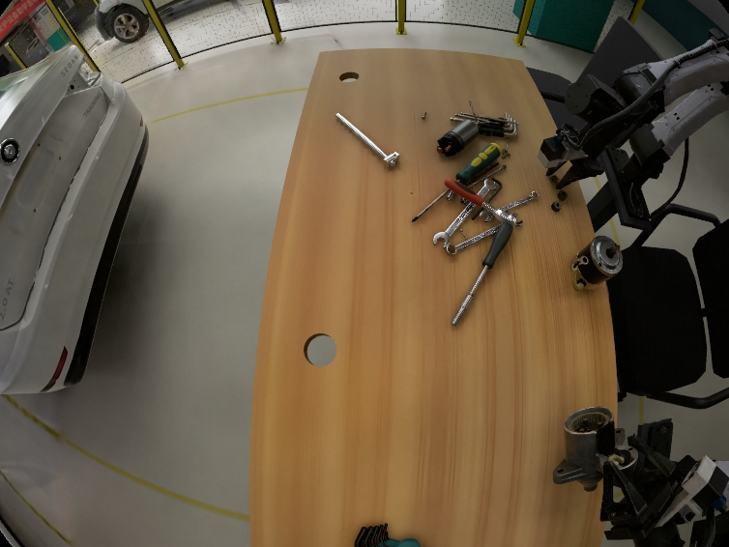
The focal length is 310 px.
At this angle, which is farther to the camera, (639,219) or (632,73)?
(639,219)

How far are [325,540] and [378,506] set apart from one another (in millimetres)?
103

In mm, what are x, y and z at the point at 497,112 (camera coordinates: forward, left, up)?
(594, -304, 369)

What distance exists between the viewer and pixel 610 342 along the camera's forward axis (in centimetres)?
40.3

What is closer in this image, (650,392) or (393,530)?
(393,530)

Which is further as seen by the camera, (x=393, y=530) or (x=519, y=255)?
(x=519, y=255)

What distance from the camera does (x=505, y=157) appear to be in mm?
536

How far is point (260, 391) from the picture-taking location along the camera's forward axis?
1.395 feet

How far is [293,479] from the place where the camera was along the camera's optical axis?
37.5 centimetres

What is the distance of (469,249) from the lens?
481 millimetres

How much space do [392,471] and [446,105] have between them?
71.3 cm

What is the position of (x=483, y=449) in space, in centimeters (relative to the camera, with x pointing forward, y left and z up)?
(37.2, -17.2, -25.5)

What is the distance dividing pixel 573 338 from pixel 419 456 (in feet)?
1.008

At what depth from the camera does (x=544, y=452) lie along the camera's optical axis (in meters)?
0.357

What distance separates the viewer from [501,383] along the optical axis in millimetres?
404

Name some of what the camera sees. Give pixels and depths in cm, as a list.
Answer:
- dark handled driver (504,239): 45.5 cm
- grey drive end housing (587,457): 25.8 cm

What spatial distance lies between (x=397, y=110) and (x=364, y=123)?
84mm

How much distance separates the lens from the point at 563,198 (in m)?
0.494
